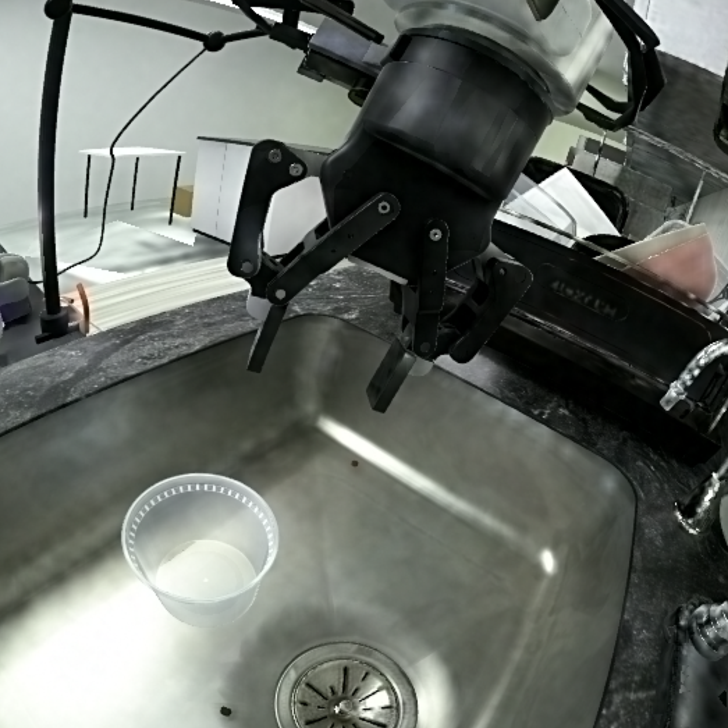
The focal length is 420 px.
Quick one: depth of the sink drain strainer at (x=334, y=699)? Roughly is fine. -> Looks like 26 cm.
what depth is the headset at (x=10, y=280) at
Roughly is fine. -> The headset at (x=10, y=280) sits about 47 cm away.
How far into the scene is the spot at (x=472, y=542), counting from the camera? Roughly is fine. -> It's about 41 cm away.
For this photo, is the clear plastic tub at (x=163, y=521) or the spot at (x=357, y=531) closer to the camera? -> The clear plastic tub at (x=163, y=521).
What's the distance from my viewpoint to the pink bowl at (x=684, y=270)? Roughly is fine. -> The pink bowl at (x=684, y=270) sits about 32 cm away.
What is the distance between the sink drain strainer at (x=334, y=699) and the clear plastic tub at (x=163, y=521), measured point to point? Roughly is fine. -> Roughly 21 cm.
